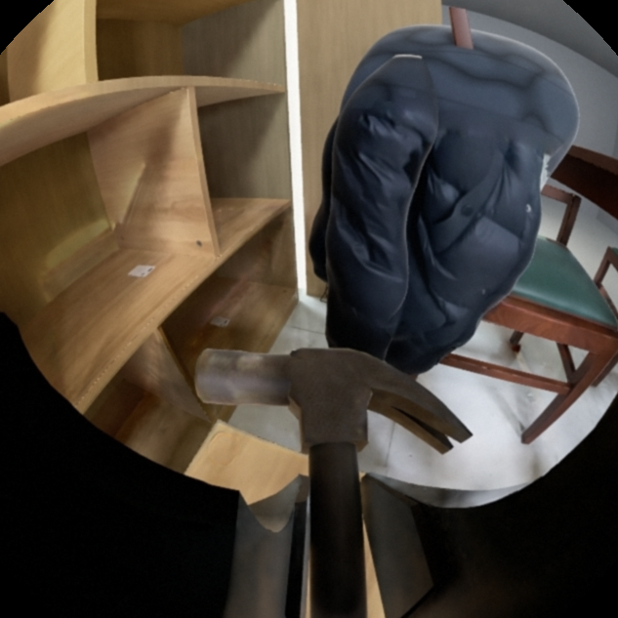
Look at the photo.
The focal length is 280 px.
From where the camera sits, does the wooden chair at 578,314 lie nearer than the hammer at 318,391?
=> No
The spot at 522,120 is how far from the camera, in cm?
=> 19.8 cm
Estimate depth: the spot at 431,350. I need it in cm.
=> 42.8 cm
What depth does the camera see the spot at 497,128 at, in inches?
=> 8.3 in
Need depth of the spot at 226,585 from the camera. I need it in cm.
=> 4.1 cm
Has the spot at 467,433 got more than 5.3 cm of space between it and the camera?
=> Yes
